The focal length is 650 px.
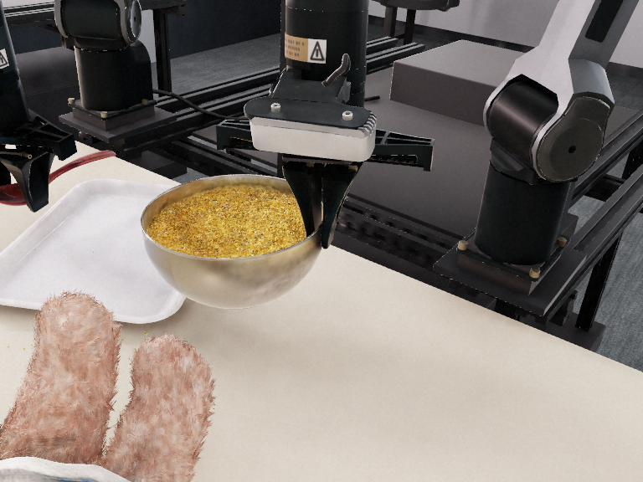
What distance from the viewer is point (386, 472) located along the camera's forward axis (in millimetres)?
449

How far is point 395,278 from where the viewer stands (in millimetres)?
662

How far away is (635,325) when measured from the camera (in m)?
1.89

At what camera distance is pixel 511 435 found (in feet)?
1.59

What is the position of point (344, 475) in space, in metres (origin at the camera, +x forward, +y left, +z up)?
(0.445, -0.016, -0.160)

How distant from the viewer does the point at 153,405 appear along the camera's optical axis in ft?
1.25

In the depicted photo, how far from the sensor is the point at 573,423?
500mm

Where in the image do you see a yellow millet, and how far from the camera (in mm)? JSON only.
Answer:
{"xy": [207, 208], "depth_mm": 567}

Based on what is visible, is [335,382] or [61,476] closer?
[61,476]

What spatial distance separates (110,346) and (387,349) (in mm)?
250

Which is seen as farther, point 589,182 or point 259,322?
point 589,182

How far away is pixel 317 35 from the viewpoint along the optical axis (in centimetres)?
43.2

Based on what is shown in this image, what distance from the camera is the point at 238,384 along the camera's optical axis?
51.6 centimetres

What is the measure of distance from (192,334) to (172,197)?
12.0 cm

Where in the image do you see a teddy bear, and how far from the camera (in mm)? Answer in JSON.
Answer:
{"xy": [147, 448], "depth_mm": 364}

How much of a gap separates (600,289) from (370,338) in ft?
3.19

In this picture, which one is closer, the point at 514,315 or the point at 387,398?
the point at 387,398

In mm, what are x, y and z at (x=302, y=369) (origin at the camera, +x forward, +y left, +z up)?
(535, 15, -105)

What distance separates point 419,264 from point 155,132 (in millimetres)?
433
